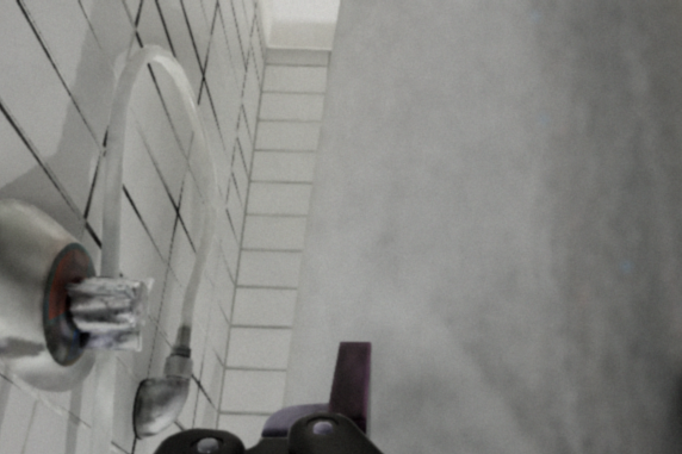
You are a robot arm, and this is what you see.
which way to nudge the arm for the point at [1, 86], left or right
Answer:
left
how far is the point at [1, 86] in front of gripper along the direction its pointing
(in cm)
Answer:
29.3 cm
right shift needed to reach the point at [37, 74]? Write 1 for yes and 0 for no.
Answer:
0
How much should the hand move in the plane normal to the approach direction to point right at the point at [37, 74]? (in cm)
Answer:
27.4 cm to the left / 6.4 cm up
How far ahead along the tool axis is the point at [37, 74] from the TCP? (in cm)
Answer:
34.2 cm
